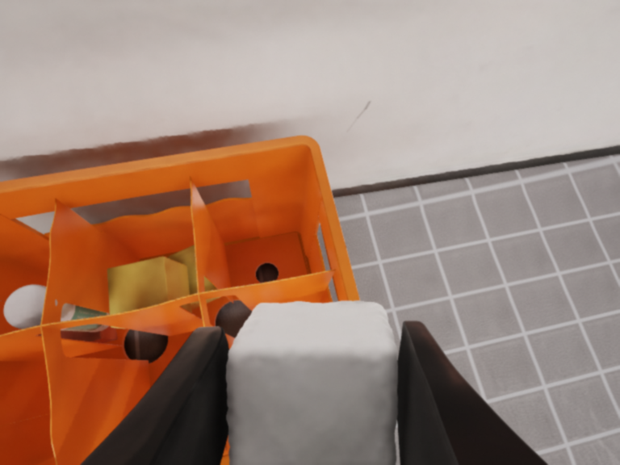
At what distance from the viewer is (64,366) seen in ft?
0.535

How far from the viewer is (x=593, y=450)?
0.265 m

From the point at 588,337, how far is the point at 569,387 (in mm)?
44

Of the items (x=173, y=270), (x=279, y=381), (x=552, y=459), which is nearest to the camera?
(x=279, y=381)

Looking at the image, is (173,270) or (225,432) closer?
(225,432)

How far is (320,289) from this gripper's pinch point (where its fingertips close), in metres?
0.131

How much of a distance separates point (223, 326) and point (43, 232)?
6.65 inches

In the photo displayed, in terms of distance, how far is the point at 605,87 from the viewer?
0.861 feet

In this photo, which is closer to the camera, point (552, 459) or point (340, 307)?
point (340, 307)

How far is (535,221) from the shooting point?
1.052 ft

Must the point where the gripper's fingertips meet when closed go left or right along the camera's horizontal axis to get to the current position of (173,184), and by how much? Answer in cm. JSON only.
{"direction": "left", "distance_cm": 7.2}

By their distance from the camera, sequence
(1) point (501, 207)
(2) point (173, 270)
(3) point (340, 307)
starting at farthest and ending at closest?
1. (1) point (501, 207)
2. (2) point (173, 270)
3. (3) point (340, 307)

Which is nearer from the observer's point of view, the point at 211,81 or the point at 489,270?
the point at 211,81

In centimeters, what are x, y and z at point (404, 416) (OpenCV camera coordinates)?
(1.9, 3.7, 7.6)

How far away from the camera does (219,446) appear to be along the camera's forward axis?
76 mm

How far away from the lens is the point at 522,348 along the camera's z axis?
28.6cm

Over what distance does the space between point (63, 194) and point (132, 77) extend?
6.6 cm

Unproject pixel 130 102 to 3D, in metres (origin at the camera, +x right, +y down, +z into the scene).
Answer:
(-0.090, -0.065, 0.186)

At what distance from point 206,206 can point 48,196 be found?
0.261 feet

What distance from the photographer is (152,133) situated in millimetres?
213

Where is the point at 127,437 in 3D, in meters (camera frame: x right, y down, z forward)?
(-0.025, 0.029, 0.052)

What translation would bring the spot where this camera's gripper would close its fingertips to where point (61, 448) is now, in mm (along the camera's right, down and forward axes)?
(-101, 59, 64)

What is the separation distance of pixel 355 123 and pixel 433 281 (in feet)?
0.462

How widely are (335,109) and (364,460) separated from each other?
0.192 m

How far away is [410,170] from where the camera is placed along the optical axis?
0.331 m

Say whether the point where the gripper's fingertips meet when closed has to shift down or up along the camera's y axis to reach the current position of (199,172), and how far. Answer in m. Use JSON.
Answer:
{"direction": "up", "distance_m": 0.059}

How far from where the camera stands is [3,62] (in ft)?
0.498
